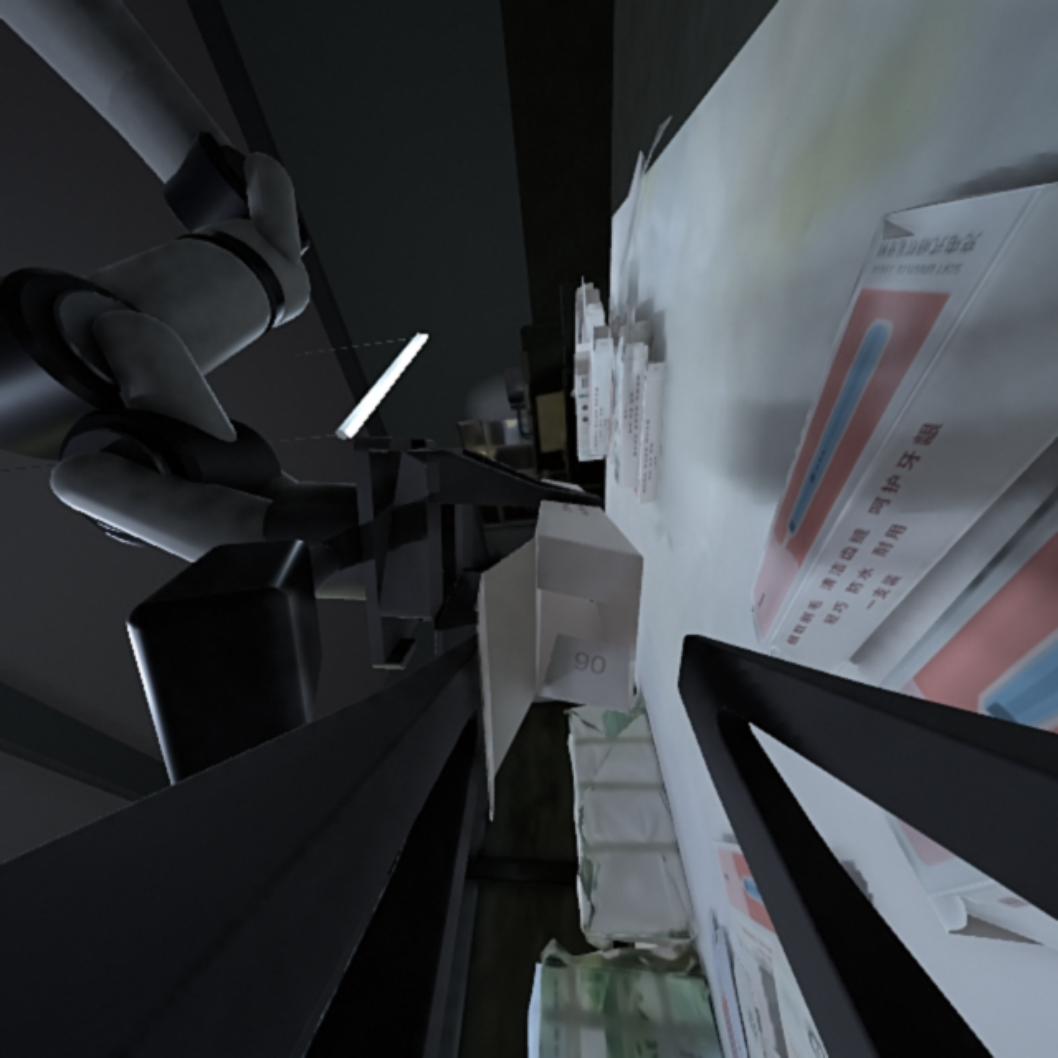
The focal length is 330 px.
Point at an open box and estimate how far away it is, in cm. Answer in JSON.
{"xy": [569, 571], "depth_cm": 9.0}
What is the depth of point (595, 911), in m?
0.453
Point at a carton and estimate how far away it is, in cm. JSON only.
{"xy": [724, 977], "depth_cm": 32.3}
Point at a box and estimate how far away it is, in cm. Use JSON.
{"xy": [653, 424], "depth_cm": 44.3}
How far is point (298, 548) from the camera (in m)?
0.090
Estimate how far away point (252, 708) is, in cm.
6.6
